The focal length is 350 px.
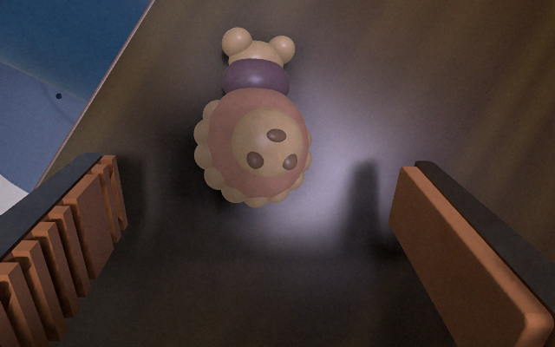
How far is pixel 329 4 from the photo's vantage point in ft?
0.31

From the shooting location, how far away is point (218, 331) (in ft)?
0.31

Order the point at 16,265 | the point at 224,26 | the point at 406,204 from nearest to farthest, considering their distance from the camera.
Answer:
the point at 16,265 < the point at 406,204 < the point at 224,26

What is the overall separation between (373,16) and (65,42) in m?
0.29

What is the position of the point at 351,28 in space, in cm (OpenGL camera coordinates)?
(2.0, 4.0, -9.6)

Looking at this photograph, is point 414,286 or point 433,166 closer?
point 433,166

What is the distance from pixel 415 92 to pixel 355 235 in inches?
1.70

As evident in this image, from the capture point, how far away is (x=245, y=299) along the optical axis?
0.10m

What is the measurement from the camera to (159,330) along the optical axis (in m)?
0.09

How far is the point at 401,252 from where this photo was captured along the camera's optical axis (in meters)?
0.10

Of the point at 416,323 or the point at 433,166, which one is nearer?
the point at 433,166

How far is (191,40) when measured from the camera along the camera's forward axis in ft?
0.31

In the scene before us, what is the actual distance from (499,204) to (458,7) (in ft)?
0.18

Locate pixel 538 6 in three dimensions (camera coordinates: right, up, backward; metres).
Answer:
(0.073, 0.047, -0.098)

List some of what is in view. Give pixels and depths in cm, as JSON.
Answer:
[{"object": "lion toy", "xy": [250, 141], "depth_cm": 7.2}]

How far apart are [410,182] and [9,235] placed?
0.06 m

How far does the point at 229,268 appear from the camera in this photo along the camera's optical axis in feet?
0.31

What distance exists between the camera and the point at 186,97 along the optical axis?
3.68 inches
